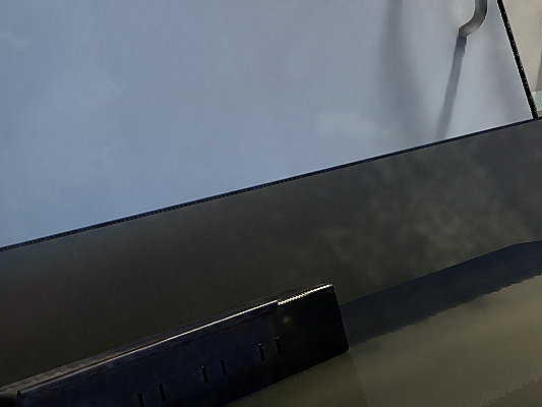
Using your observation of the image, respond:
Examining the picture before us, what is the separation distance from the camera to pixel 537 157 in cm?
93.0

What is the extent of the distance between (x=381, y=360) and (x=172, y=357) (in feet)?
0.38

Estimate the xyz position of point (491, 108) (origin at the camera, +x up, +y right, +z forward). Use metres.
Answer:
(0.065, 0.150, 0.475)

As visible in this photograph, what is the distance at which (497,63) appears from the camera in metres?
0.48

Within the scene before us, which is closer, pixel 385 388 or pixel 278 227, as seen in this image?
pixel 385 388

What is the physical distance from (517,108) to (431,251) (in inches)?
14.56

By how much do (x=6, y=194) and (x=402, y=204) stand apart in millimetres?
569

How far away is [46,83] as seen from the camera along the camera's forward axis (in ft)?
1.15

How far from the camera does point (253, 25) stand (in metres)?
0.41

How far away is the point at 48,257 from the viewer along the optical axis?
25.34 inches

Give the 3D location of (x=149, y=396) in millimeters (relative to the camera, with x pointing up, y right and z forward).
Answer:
(-100, -63, 357)

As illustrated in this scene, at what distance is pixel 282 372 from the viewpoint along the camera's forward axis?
40.5 cm

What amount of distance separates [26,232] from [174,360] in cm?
10.3

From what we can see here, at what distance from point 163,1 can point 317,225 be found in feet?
1.40

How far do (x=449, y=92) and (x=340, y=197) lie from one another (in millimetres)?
337

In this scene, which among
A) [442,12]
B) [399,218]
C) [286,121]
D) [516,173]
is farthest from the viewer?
[516,173]

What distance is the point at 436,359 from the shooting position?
1.173 feet

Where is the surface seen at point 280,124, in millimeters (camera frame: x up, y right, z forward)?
(46, 5, 403)

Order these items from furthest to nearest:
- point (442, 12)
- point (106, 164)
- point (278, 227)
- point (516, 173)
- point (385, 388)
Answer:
point (516, 173)
point (278, 227)
point (442, 12)
point (106, 164)
point (385, 388)

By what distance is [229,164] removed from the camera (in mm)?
385

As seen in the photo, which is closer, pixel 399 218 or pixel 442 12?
pixel 442 12

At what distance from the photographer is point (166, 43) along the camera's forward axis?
38.1 centimetres

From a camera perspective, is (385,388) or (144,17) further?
(144,17)
